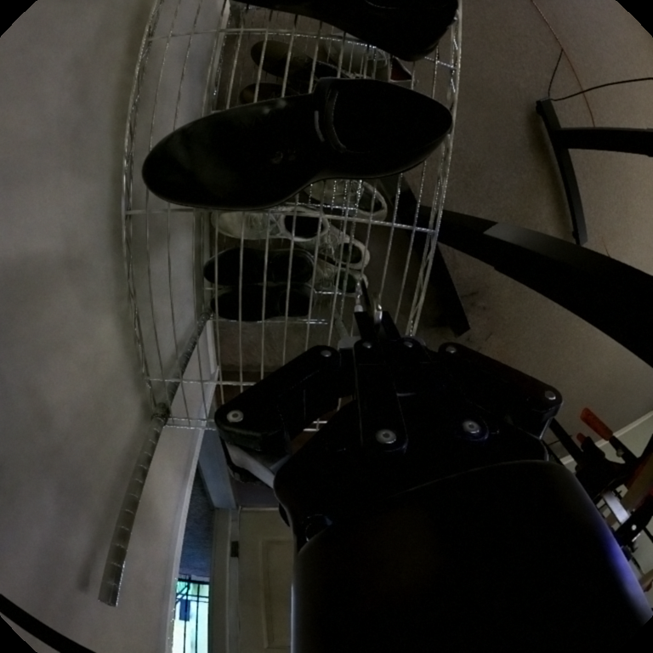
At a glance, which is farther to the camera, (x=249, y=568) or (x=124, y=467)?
(x=249, y=568)

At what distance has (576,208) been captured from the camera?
914 millimetres

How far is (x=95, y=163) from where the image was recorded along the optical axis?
24.5 cm

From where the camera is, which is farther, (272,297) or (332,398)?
(272,297)

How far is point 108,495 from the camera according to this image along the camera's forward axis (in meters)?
0.277

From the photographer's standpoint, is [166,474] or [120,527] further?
[166,474]

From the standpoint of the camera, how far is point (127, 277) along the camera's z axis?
1.069 feet

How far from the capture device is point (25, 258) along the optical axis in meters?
0.163

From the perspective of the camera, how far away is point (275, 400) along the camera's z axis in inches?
3.72

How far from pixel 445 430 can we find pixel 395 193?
0.886 metres

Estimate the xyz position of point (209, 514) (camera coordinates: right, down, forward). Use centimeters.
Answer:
(-74.5, 120.0, 155.5)

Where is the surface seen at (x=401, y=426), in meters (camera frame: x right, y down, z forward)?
(0.020, 0.027, 0.077)

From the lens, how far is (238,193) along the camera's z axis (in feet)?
0.862

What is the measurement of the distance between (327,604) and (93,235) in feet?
1.315

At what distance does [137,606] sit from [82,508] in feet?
0.696

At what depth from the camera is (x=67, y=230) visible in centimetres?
22.1

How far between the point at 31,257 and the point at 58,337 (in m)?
0.089
